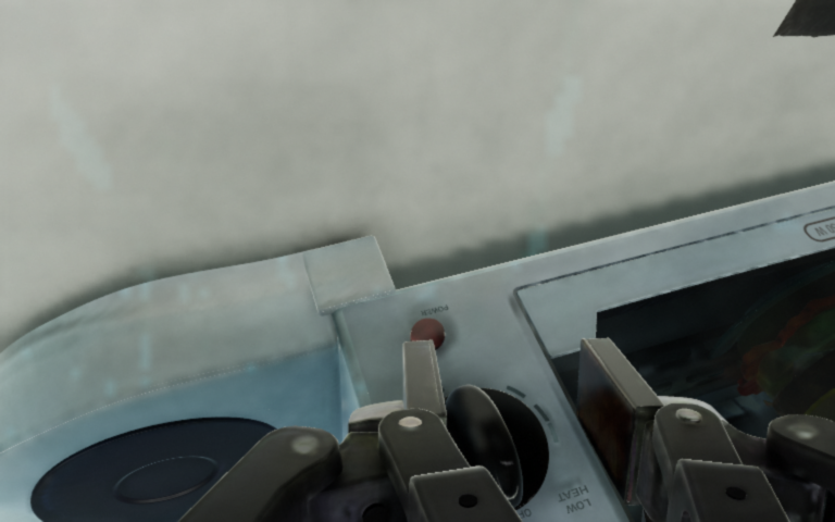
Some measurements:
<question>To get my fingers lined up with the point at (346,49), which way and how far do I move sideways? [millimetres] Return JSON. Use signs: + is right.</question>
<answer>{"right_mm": -38}</answer>
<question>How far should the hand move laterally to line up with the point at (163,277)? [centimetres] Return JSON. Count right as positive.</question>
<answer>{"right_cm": -10.1}</answer>
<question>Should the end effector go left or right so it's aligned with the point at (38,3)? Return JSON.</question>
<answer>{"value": "left"}</answer>
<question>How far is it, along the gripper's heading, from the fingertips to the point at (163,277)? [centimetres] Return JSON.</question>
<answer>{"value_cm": 7.1}</answer>
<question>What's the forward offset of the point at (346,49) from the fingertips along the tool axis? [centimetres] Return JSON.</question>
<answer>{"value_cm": 4.2}</answer>
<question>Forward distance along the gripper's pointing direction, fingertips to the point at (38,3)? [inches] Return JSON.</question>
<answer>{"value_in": 0.5}</answer>
